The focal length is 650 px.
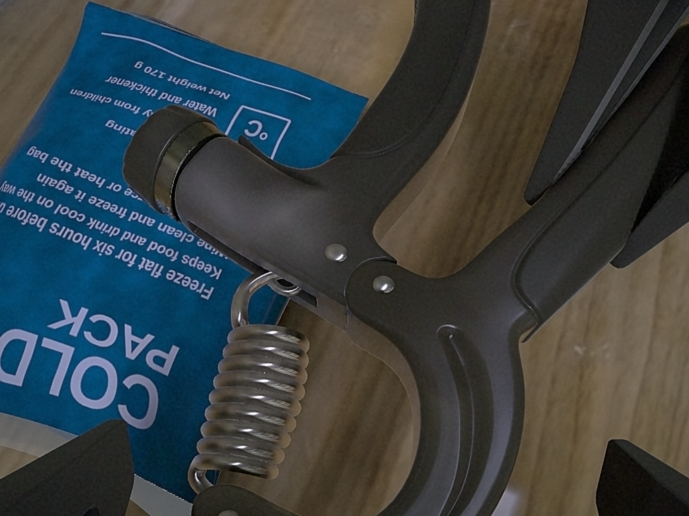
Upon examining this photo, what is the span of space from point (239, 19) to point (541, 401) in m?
0.201

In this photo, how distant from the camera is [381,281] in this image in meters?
0.120

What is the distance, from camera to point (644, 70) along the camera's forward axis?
143 mm

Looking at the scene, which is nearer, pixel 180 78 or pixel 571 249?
pixel 571 249

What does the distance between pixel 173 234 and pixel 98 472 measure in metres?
0.128

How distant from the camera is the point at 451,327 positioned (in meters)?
0.118

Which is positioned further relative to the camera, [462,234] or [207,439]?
[462,234]

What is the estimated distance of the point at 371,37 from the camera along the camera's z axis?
0.920 ft

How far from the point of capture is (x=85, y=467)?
9.6 centimetres

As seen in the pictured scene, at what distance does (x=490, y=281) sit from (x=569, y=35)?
202mm

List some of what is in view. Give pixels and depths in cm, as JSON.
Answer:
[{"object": "black grip strengthener", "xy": [328, 240], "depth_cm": 12.5}]

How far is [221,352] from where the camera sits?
0.682ft

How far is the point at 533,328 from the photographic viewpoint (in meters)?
0.125

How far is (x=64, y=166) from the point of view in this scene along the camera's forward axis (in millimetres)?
228

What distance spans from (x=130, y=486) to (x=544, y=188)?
3.92 inches

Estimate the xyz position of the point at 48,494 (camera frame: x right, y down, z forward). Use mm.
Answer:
(-39, 31, 86)

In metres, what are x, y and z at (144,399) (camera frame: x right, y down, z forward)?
(-0.063, 0.044, 0.203)

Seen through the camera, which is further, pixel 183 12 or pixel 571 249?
pixel 183 12
